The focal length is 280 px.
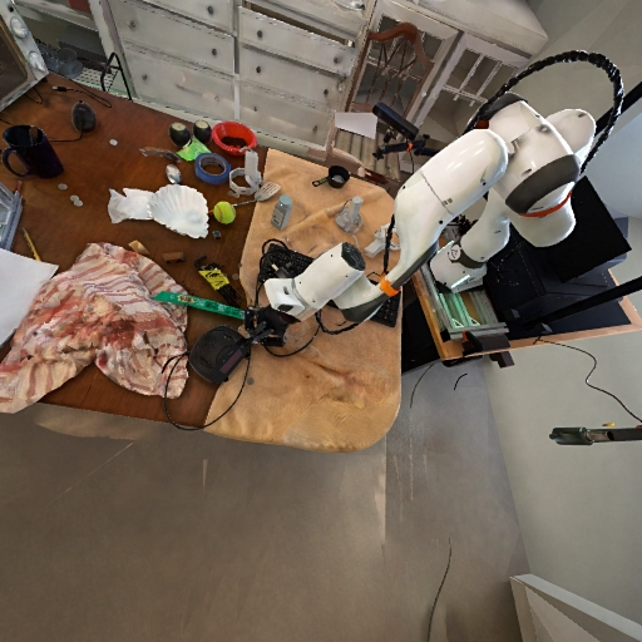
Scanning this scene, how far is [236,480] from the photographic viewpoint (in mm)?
1284

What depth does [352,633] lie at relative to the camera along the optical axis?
46.72 inches

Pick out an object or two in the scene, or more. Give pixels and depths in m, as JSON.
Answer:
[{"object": "light tan mat", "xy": [342, 414], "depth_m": 0.737}, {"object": "dark mug", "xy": [36, 159], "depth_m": 0.720}, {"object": "red striped towel", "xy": [60, 321], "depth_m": 0.584}, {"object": "drawer", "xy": [205, 39], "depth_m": 1.596}, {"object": "black computer mouse", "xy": [79, 119], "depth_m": 0.836}]

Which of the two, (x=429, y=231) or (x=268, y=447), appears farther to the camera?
(x=268, y=447)

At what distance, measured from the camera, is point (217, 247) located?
2.736 feet

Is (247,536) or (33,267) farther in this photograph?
(247,536)

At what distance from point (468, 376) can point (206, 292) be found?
1.756 m

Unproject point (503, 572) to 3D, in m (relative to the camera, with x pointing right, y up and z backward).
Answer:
(0.954, -1.315, -1.442)

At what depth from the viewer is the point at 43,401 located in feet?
1.922

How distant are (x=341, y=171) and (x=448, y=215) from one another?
2.369ft

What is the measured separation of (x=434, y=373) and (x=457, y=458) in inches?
19.74

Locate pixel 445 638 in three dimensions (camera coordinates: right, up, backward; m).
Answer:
(0.573, -1.461, -1.267)

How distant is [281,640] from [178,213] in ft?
5.478

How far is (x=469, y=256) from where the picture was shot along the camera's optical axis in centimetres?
88.3

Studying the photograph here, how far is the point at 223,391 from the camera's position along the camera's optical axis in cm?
68.4

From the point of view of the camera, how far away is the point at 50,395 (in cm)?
59.3

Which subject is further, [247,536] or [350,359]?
[247,536]

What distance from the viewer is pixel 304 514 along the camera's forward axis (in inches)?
51.35
